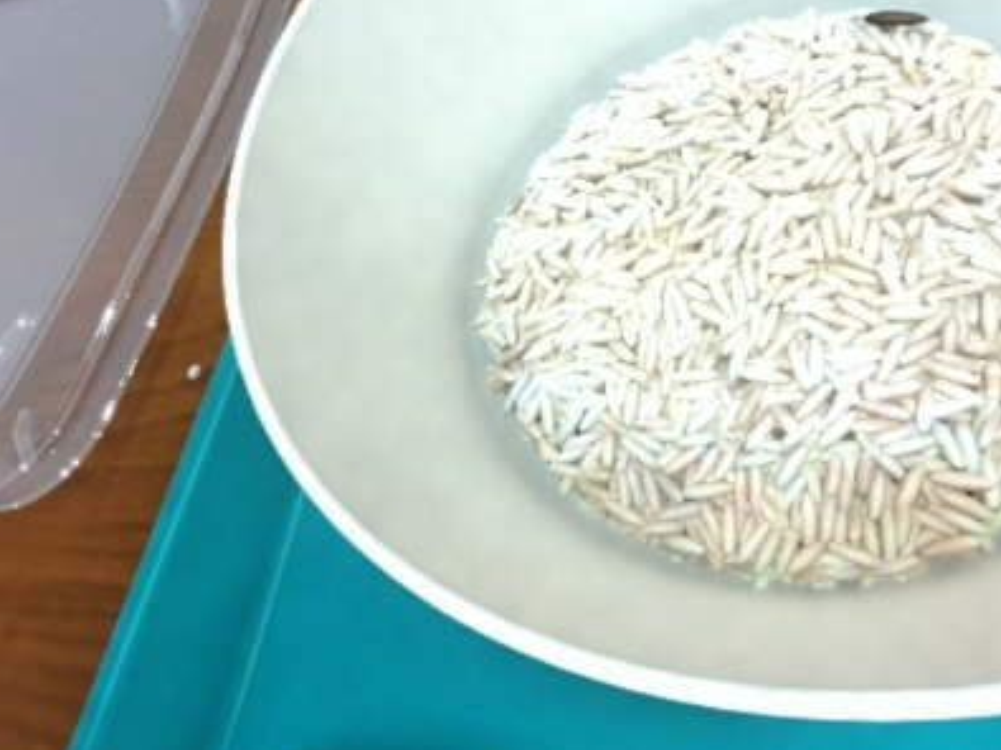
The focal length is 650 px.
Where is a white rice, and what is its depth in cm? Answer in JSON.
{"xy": [873, 502], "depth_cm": 7.5}
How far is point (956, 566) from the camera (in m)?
0.07
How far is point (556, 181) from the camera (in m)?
0.11
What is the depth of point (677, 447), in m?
0.08
